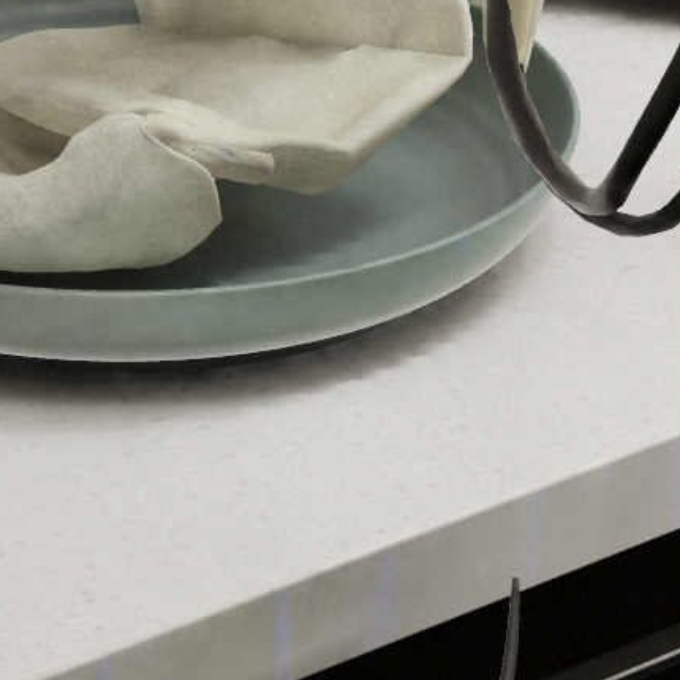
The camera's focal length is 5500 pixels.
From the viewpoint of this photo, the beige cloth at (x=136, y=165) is 1.4 m away.
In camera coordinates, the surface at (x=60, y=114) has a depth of 1.5 m.
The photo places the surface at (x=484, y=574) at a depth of 1.4 m.
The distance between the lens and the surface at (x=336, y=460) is 1.4 m.
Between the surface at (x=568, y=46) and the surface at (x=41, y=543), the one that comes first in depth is the surface at (x=41, y=543).
